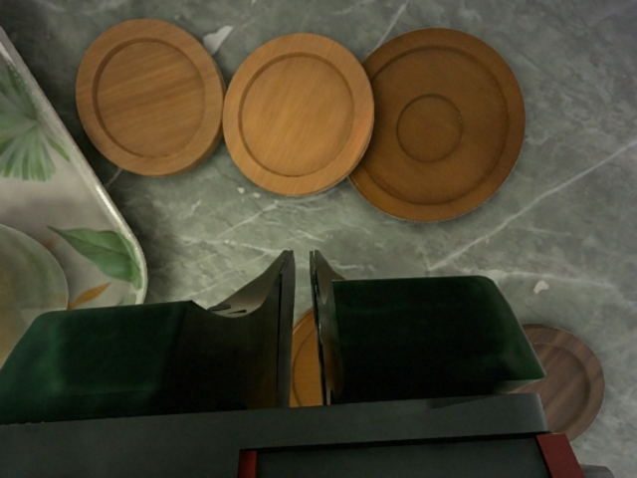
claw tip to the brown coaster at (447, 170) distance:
10.0 cm
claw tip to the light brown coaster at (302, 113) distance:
7.8 cm
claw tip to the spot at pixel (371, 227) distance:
6.1 cm
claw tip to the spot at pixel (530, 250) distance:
15.4 cm
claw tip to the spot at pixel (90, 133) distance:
15.1 cm
